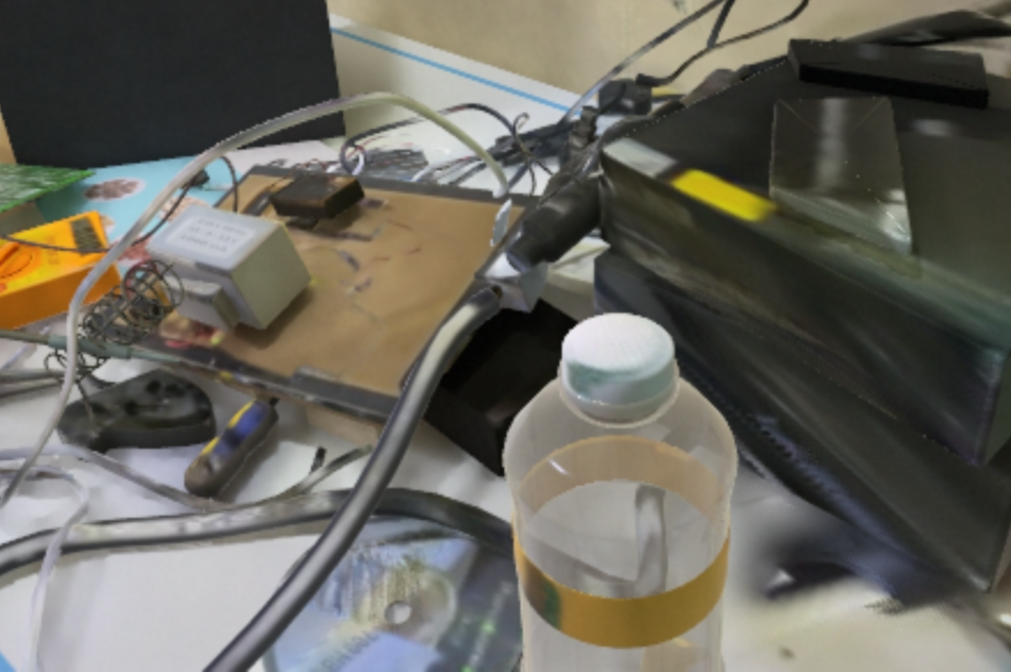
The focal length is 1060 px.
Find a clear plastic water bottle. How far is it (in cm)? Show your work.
Pixel: (611, 571)
Opposite edges: (511, 516), (730, 516)
Apparent size = 730 - 511 = 219 px
Physical size ~ 7.0 cm
Depth = focal length * physical size / apparent size = 1060 * 7.0 / 219 = 33.9 cm
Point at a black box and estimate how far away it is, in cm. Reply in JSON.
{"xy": [791, 178], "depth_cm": 48.1}
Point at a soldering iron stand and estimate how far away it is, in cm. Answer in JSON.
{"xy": [97, 417], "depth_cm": 58.0}
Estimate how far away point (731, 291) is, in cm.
49.6
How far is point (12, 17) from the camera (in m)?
0.778
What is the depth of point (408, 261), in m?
0.611
